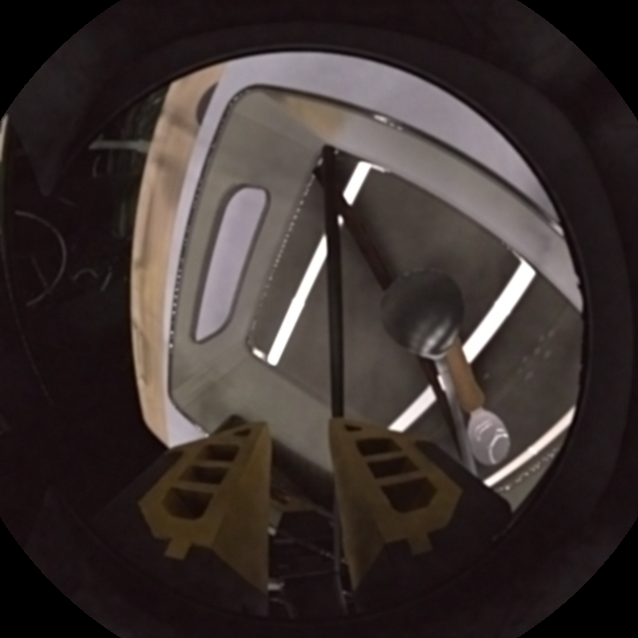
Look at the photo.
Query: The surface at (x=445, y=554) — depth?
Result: 2.5 cm
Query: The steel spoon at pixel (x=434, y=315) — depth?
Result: 10.9 cm
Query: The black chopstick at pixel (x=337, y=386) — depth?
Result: 10.5 cm
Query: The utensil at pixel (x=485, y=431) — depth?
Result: 13.4 cm
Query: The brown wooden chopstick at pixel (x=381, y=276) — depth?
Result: 12.6 cm
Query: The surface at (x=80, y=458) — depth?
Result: 76.9 cm
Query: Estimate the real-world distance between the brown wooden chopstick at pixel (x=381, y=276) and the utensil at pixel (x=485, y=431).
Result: 12.3 cm
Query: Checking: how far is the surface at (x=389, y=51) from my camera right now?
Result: 0.9 cm
